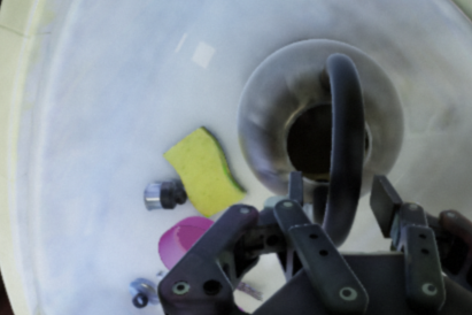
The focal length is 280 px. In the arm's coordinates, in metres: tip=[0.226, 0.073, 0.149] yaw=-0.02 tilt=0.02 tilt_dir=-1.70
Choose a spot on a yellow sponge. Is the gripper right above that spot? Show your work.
Yellow sponge: at (196, 156)
Spot straight below the gripper: (312, 111)
Gap right in the image ≈ -0.150 m
Gap up in the image ≈ -0.058 m
Image right, in the arm's axes = (cos(yaw), sin(yaw)) = (cos(-0.02), sin(-0.02)) = (1.000, -0.020)
Image up, in the arm's axes = (-sin(yaw), cos(yaw)) = (0.020, 1.000)
Move = gap right · image right + gap up · image up = -0.150 · (1.000, -0.020) + (-0.058) · (0.020, 1.000) = (-0.151, -0.055) m
Target = tip + move = (0.226, 0.073) + (-0.151, -0.055) = (0.075, 0.018) m
Distance to move = √((-0.151)² + (-0.055)²) = 0.161 m
Lined up (within 0.02 m)? 0.161 ≥ 0.02, so no
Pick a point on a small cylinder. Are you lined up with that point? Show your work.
Small cylinder: at (154, 199)
Spot straight below the gripper: (312, 111)
Gap right in the image ≈ -0.219 m
Gap up in the image ≈ -0.118 m
Image right, in the arm's axes = (cos(yaw), sin(yaw)) = (cos(-0.02), sin(-0.02)) = (1.000, -0.020)
Image up, in the arm's axes = (-sin(yaw), cos(yaw)) = (0.020, 1.000)
Move = gap right · image right + gap up · image up = -0.219 · (1.000, -0.020) + (-0.118) · (0.020, 1.000) = (-0.221, -0.114) m
Target = tip + move = (0.226, 0.073) + (-0.221, -0.114) = (0.005, -0.041) m
Distance to move = √((-0.221)² + (-0.114)²) = 0.249 m
Lined up (within 0.02 m)? 0.249 ≥ 0.02, so no
